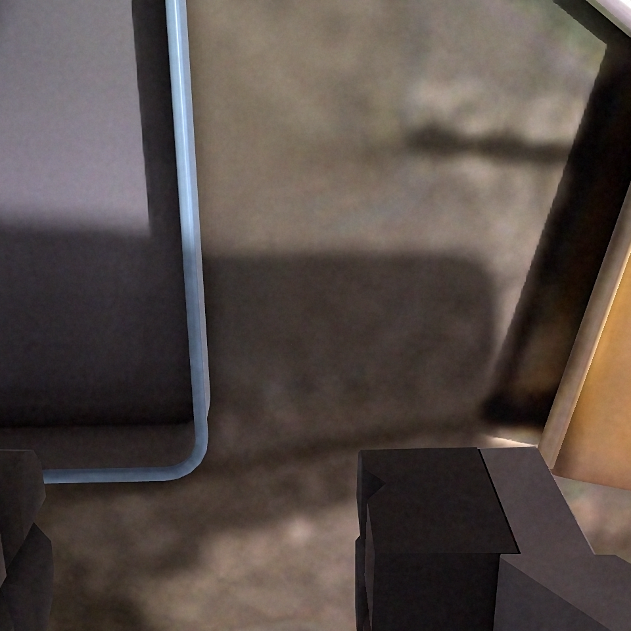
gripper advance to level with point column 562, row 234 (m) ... 0.076
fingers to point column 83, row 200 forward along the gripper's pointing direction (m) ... 0.072
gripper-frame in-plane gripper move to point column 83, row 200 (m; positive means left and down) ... 0.026, -0.012
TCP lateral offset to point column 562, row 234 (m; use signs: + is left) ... -0.052
